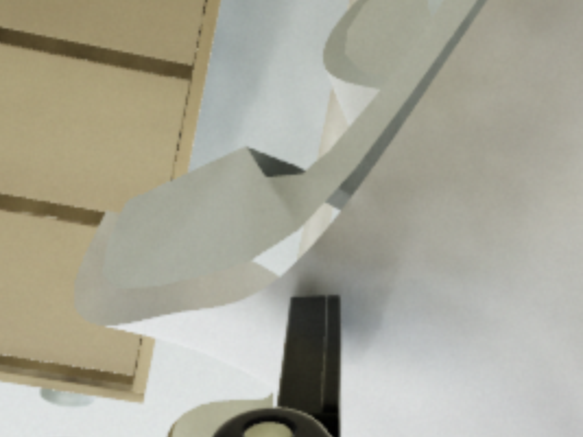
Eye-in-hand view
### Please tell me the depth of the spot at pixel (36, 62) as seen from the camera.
1.722m

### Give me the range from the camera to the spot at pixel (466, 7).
0.201m

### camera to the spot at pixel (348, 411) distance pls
0.197m

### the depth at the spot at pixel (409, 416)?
0.186m

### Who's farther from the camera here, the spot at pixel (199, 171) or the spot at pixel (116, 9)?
the spot at pixel (116, 9)

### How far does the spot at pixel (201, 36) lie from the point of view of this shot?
1.730m

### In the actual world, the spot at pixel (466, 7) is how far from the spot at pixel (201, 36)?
1.554m

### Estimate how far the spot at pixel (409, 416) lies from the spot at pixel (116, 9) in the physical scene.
1.589m

